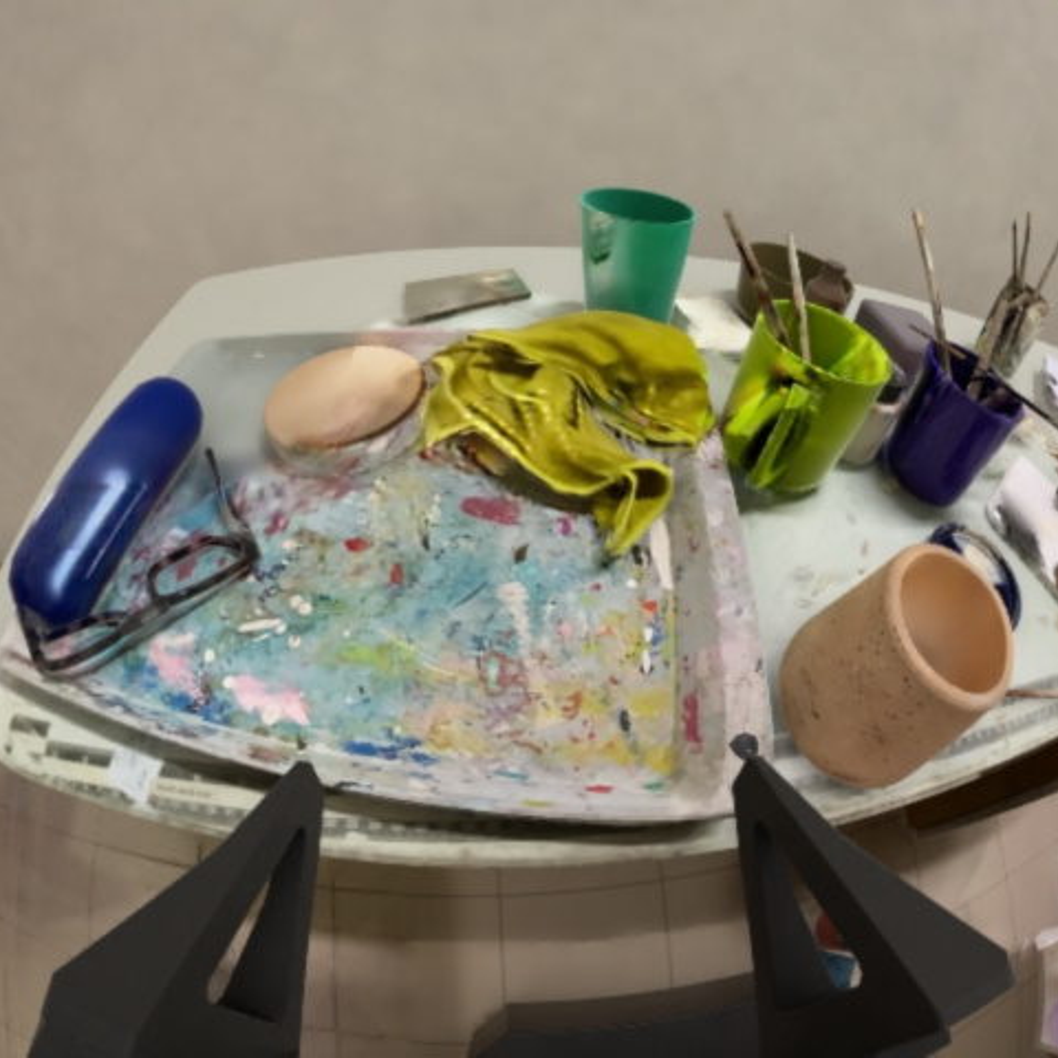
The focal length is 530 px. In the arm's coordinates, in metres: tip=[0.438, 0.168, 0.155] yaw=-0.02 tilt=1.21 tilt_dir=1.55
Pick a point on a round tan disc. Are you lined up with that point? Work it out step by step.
Round tan disc: at (316, 404)
Going straight down, the gripper lands at: (522, 827)
Offset right in the picture ≈ -0.127 m
Offset up in the picture ≈ 0.229 m
Picture right, in the arm's axes = (cos(yaw), sin(yaw)) = (cos(-0.02), sin(-0.02)) = (1.000, -0.020)
Picture up, in the arm's axes = (-sin(yaw), cos(yaw)) = (0.020, 1.000)
Move = offset right × picture right + offset up × picture up = -0.127 × (1.000, -0.020) + 0.229 × (0.020, 1.000) = (-0.122, 0.232) m
Target = tip + move = (0.438, 0.168) + (-0.122, 0.232) = (0.316, 0.400) m
Length of the move = √((-0.122)² + 0.232²) = 0.262 m
Lined up (within 0.02 m)? 0.262 ≥ 0.02, so no
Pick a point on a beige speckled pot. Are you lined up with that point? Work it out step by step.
Beige speckled pot: at (922, 644)
Going straight down, the gripper lands at: (522, 827)
Offset right in the picture ≈ 0.210 m
Offset up in the picture ≈ 0.062 m
Picture right, in the arm's axes = (cos(yaw), sin(yaw)) = (cos(-0.02), sin(-0.02)) = (1.000, -0.020)
Picture up, in the arm's axes = (-sin(yaw), cos(yaw)) = (0.020, 1.000)
Move = offset right × picture right + offset up × picture up = 0.210 × (1.000, -0.020) + 0.062 × (0.020, 1.000) = (0.211, 0.058) m
Target = tip + move = (0.438, 0.168) + (0.211, 0.058) = (0.649, 0.226) m
Length of the move = √(0.211² + 0.058²) = 0.219 m
Lined up (within 0.02 m)? 0.219 ≥ 0.02, so no
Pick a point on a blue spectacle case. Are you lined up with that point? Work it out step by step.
Blue spectacle case: at (124, 459)
Going straight down, the gripper lands at: (522, 827)
Offset right in the picture ≈ -0.223 m
Offset up in the picture ≈ 0.157 m
Picture right, in the arm's axes = (cos(yaw), sin(yaw)) = (cos(-0.02), sin(-0.02)) = (1.000, -0.020)
Picture up, in the arm's axes = (-sin(yaw), cos(yaw)) = (0.020, 1.000)
Move = offset right × picture right + offset up × picture up = -0.223 × (1.000, -0.020) + 0.157 × (0.020, 1.000) = (-0.220, 0.161) m
Target = tip + move = (0.438, 0.168) + (-0.220, 0.161) = (0.218, 0.329) m
Length of the move = √((-0.220)² + 0.161²) = 0.273 m
Lined up (within 0.02 m)? 0.273 ≥ 0.02, so no
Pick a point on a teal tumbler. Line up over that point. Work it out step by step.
Teal tumbler: at (646, 276)
Going straight down, the gripper lands at: (522, 827)
Offset right in the picture ≈ 0.090 m
Offset up in the picture ≈ 0.327 m
Picture right, in the arm's axes = (cos(yaw), sin(yaw)) = (cos(-0.02), sin(-0.02)) = (1.000, -0.020)
Picture up, in the arm's axes = (-sin(yaw), cos(yaw)) = (0.020, 1.000)
Move = offset right × picture right + offset up × picture up = 0.090 × (1.000, -0.020) + 0.327 × (0.020, 1.000) = (0.097, 0.325) m
Target = tip + move = (0.438, 0.168) + (0.097, 0.325) = (0.535, 0.493) m
Length of the move = √(0.097² + 0.325²) = 0.339 m
Lined up already (within 0.02 m)? 0.339 ≥ 0.02, so no
